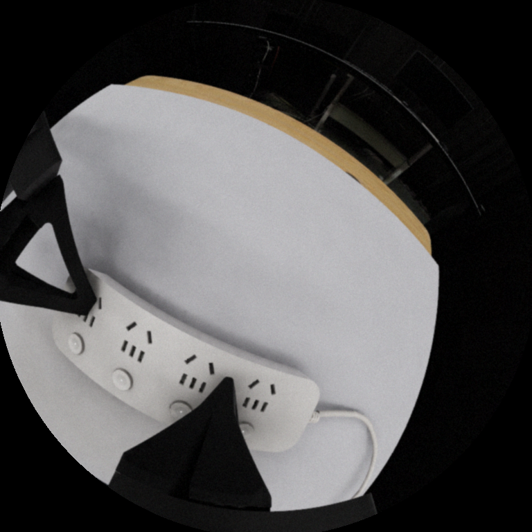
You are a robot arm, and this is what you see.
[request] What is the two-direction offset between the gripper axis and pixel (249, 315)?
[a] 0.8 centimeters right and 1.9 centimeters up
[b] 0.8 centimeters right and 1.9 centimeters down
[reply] a
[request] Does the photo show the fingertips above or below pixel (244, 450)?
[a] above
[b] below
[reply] a
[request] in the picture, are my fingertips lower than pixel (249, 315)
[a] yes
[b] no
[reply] a
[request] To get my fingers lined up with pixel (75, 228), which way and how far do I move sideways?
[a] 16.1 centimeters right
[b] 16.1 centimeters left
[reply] b
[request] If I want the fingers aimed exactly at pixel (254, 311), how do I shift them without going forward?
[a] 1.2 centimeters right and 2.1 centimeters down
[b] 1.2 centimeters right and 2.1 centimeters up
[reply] b
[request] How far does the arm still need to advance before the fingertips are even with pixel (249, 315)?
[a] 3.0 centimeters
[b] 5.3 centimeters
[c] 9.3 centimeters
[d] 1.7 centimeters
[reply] b
